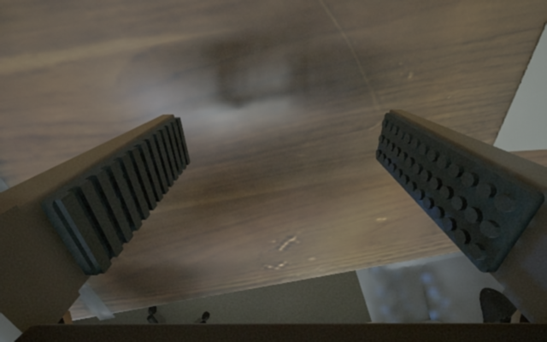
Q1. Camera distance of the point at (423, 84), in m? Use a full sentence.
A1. The distance between the lens and the point at (423, 84) is 0.142 metres.

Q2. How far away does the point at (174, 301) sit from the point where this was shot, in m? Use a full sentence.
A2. The point at (174, 301) appears at a camera distance of 0.219 metres.

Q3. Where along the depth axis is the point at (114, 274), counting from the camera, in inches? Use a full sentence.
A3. The distance from the camera to the point at (114, 274) is 7.7 inches.

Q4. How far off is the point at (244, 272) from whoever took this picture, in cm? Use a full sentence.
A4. Relative to the camera, the point at (244, 272) sits at a depth of 20.8 centimetres.

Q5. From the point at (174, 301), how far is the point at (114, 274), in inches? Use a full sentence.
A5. Going straight from the point at (174, 301) to the point at (114, 274) covers 2.4 inches.

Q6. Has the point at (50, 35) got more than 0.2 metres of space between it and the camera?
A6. no

